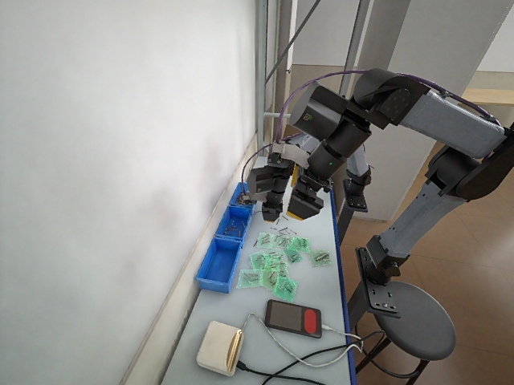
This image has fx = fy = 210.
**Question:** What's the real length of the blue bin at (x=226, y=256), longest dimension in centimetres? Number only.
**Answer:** 15.7

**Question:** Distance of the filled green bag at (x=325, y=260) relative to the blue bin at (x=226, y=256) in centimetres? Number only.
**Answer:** 31.9

